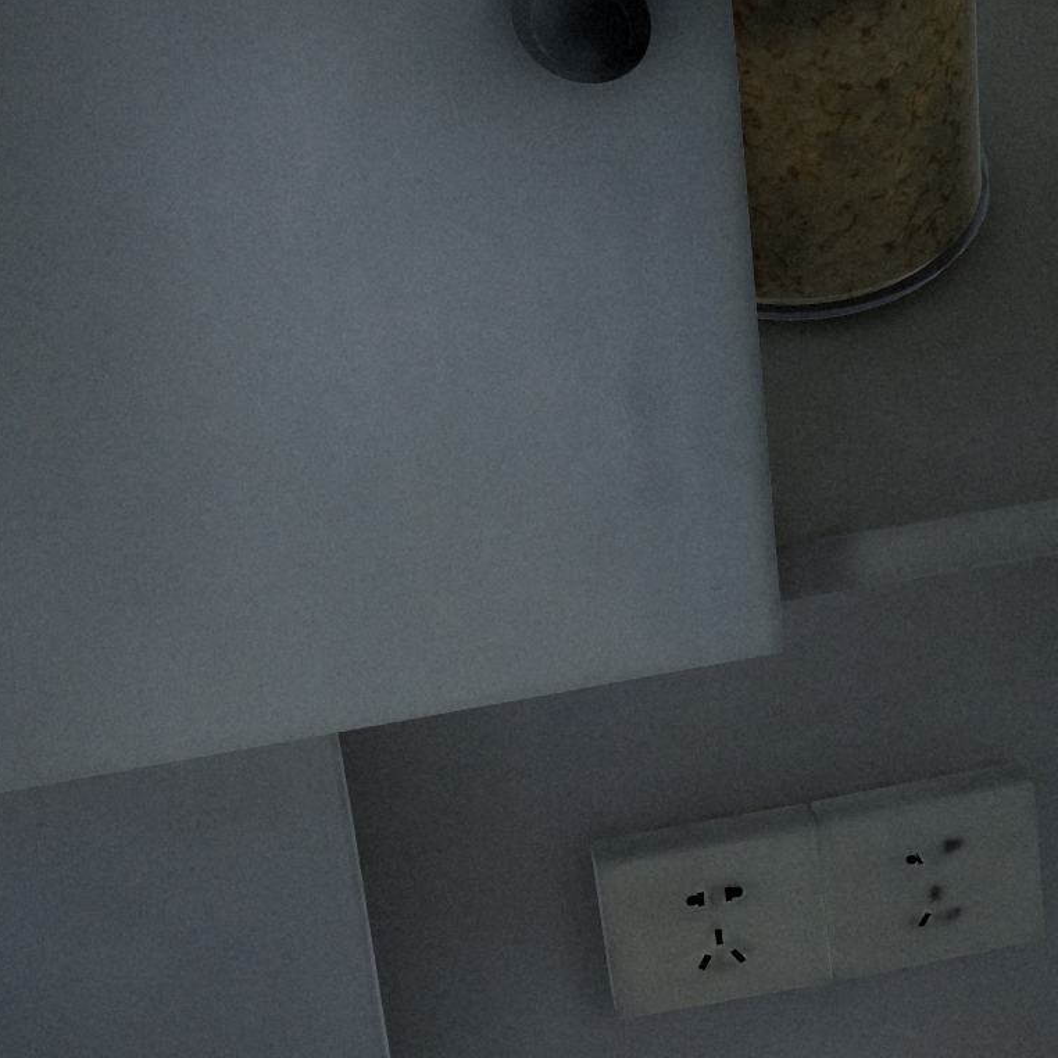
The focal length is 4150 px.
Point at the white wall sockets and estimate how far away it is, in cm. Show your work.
Position in the image: (739, 940)
Opposite edges: (602, 931), (1038, 850)
Apparent size = √((1038 − 602)² + (931 − 850)²) = 443 px
Real size ≈ 17.0 cm
Depth = focal length × real size ÷ apparent size = 4150 × 17.0 ÷ 443 = 159.3 cm
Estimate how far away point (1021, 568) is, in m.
1.522
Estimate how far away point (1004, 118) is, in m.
1.130
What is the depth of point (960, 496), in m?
1.012
